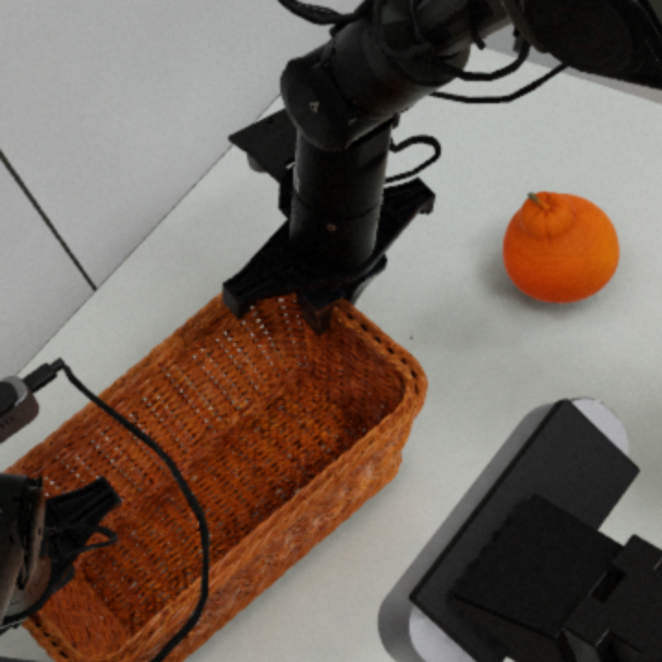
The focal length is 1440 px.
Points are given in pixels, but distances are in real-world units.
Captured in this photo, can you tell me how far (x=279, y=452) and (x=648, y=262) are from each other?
0.308m

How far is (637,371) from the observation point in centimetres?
101.7

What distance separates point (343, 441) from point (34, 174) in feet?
1.110

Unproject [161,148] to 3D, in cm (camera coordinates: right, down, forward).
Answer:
(-14.6, -15.7, 123.7)

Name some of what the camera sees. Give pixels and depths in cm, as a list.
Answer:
- orange [541,246]: 103.2 cm

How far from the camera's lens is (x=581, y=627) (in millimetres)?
346

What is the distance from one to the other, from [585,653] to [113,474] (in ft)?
2.379

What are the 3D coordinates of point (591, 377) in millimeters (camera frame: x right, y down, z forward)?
(185, 33, 1026)

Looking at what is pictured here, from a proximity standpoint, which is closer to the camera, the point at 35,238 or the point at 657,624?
the point at 657,624

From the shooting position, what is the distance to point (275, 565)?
984 mm

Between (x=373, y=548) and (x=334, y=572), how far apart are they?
0.103 ft

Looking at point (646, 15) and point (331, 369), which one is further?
point (331, 369)

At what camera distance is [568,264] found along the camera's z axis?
1.029 metres

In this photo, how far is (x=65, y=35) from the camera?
111.8 centimetres

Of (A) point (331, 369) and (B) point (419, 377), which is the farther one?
(A) point (331, 369)

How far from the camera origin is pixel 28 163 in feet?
3.733

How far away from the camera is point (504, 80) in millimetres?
1235

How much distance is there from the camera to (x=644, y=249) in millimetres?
1079
